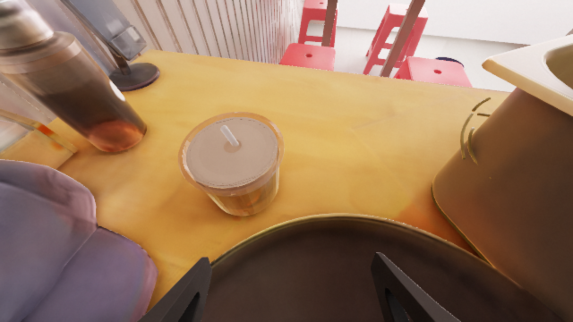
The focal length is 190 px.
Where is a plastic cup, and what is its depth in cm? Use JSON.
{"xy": [230, 205], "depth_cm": 17.8}
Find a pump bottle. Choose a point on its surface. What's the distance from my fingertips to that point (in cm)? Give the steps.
Where the fingertips would meet: pixel (291, 261), depth ≈ 10.3 cm
Pump bottle: pixel (86, 102), depth ≈ 20.2 cm
Ahead = object depth - fingertip depth = 20.2 - 10.3 = 9.9 cm
Right of the fingertips ≈ -21.9 cm
Down from the fingertips ≈ -11.9 cm
Total distance = sqrt(ahead^2 + right^2 + down^2) = sqrt(9.9^2 + (-21.9)^2 + (-11.9)^2) = 26.8 cm
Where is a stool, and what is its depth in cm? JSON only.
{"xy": [399, 12], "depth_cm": 141.4}
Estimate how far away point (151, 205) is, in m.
0.216
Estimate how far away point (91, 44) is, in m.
0.335
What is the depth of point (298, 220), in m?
0.174
